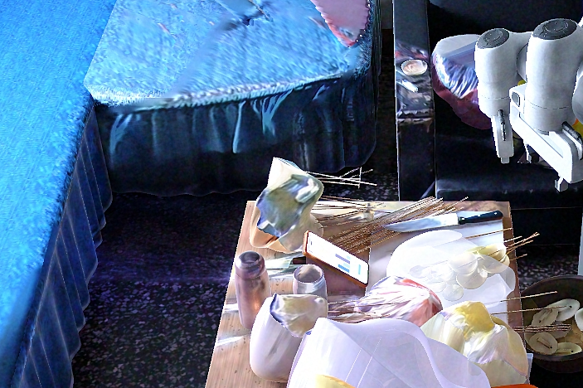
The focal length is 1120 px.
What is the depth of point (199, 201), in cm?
347.6
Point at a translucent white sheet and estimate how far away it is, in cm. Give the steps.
Location: (445, 267)
Edges: (404, 242), (501, 300)
Apparent size = √((501 − 404)² + (300 − 242)²) = 113 px
Physical size ≈ 26.0 cm
Distance = focal length × physical size ÷ apparent size = 1120 × 26.0 ÷ 113 = 257.7 cm
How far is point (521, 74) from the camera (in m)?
2.384
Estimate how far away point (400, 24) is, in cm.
326.2
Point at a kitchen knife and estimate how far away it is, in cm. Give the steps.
Location: (417, 222)
Edges: (387, 229), (457, 218)
Apparent size = √((457 − 387)² + (229 − 218)²) = 71 px
Physical size ≈ 17.2 cm
Distance = focal length × physical size ÷ apparent size = 1120 × 17.2 ÷ 71 = 271.3 cm
